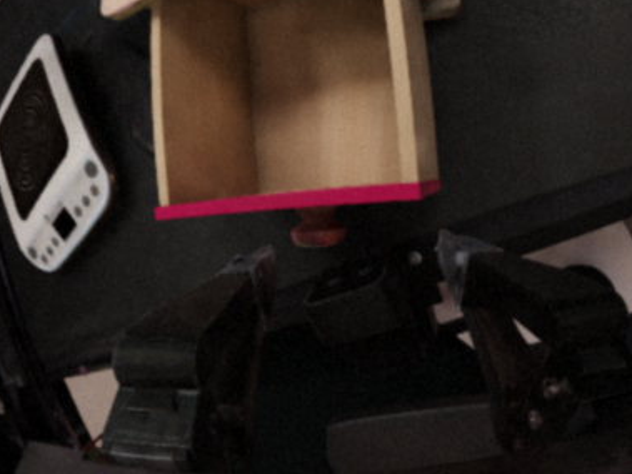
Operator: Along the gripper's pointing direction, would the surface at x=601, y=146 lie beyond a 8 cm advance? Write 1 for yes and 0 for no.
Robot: 0
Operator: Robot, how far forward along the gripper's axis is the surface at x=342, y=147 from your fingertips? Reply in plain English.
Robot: The surface at x=342, y=147 lies ahead of the gripper tips, along the gripper axis, by 8.3 cm.
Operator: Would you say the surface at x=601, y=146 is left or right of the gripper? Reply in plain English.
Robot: Relative to my fingers, the surface at x=601, y=146 is on my right.
